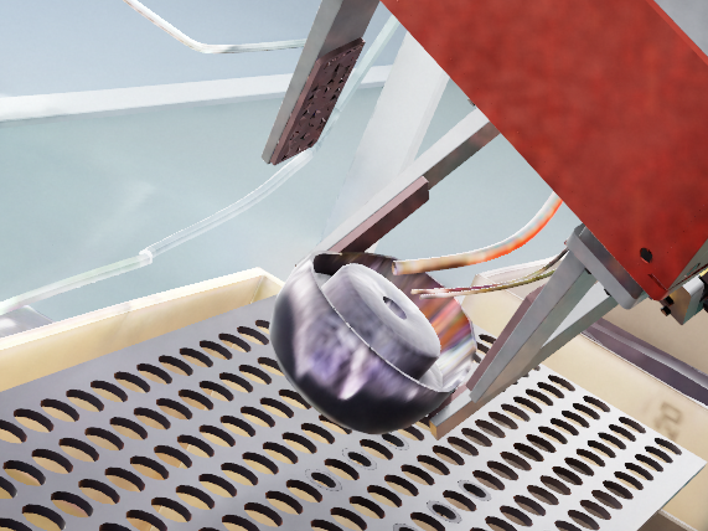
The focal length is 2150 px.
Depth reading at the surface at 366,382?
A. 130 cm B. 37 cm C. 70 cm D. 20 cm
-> C
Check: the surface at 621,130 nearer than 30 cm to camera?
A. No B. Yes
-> A
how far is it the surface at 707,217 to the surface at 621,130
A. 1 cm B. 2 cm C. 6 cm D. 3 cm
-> D
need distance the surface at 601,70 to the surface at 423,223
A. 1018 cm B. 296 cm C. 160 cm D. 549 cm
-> C
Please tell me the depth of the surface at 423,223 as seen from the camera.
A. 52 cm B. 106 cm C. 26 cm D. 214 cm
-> D
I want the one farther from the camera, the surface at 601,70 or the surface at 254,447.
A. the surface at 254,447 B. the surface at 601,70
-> A
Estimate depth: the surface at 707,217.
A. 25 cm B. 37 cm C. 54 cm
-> C
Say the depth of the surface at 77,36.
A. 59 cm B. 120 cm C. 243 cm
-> C
